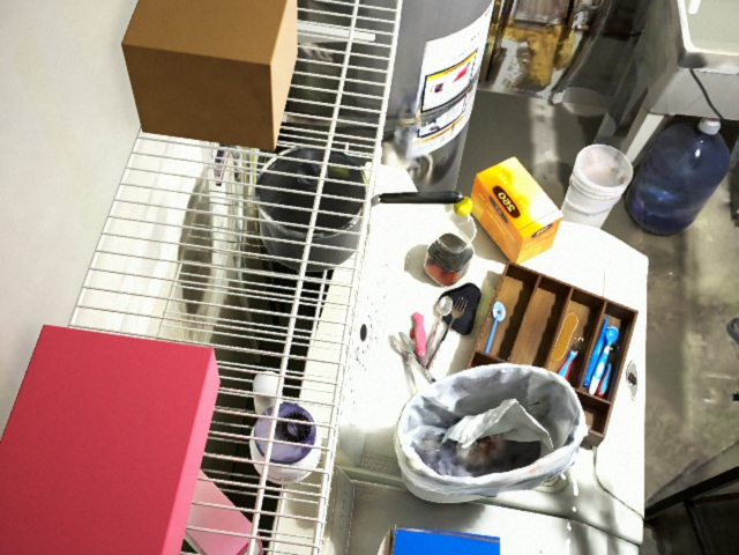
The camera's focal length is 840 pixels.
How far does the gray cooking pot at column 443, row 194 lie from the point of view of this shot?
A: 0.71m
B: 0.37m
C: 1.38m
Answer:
C
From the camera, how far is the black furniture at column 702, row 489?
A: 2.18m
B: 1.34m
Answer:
A
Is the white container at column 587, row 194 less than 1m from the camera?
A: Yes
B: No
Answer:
B
